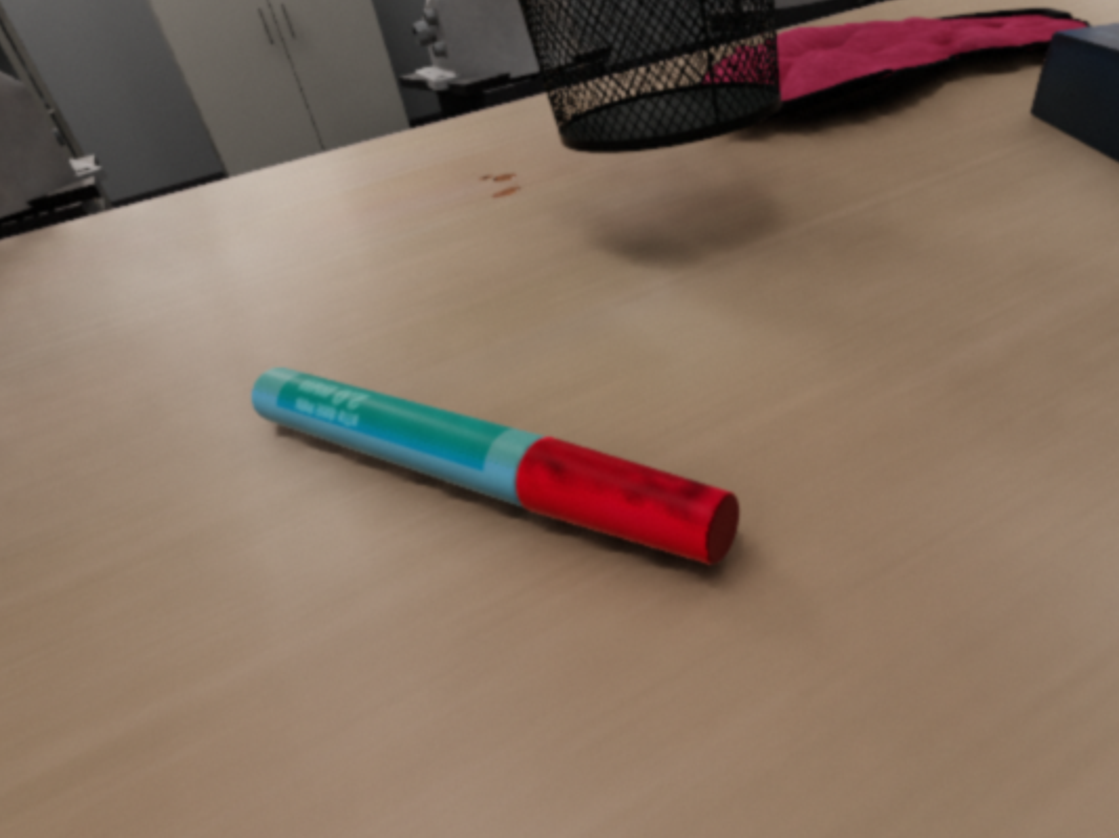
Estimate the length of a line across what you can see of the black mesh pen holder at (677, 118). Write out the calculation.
True size: about 7.7 cm
Opposite edges: (531, 38), (774, 22)
Size in pixels = sqrt((774 - 531)^2 + (38 - 22)^2) = 244 px
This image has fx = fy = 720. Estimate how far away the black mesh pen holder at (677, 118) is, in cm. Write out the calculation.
Distance from the camera = focal length * true size / size in pixels = 720 * 7.7 / 244 = 22.7 cm
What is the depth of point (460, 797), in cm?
10.6
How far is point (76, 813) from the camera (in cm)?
11.5
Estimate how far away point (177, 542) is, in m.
0.17
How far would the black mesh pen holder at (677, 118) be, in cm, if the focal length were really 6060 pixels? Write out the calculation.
Distance from the camera = focal length * true size / size in pixels = 6060 * 7.7 / 244 = 191.2 cm
